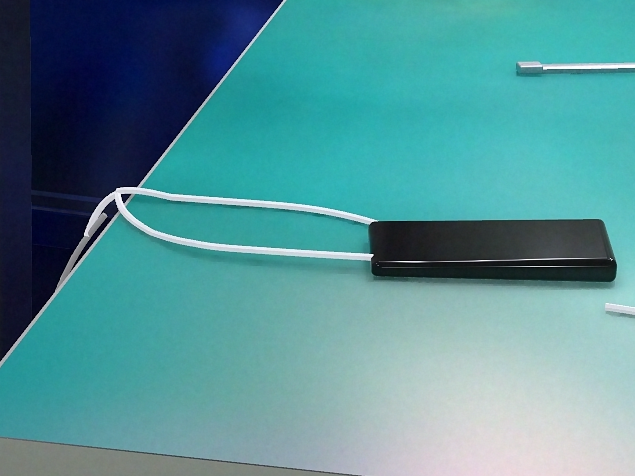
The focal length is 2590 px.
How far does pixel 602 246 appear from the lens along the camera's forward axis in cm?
168.1

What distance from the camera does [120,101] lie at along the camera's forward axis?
3061mm

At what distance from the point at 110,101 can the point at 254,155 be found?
1.192m

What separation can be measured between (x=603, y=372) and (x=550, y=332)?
6.6cm

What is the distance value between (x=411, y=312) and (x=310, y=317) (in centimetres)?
6.4

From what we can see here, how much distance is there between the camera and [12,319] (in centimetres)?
273.2

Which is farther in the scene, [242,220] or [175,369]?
[242,220]

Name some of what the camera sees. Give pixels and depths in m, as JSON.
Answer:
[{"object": "silver metal bar", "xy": [548, 70], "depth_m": 2.119}, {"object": "black rectangular box", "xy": [394, 247], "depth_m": 1.682}]

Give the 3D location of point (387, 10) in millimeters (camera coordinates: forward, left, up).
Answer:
(2295, -62, 201)

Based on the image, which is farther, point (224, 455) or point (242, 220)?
point (242, 220)

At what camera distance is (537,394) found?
1493 mm

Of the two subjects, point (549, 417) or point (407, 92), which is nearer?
point (549, 417)

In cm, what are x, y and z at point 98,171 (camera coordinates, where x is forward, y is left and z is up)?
(309.9, 26.2, 8.0)

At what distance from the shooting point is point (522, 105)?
80.12 inches

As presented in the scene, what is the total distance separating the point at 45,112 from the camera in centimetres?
309.1

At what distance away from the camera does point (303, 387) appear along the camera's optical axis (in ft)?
4.893

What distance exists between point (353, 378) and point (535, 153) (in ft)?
1.510

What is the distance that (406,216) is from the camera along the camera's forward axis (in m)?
1.778
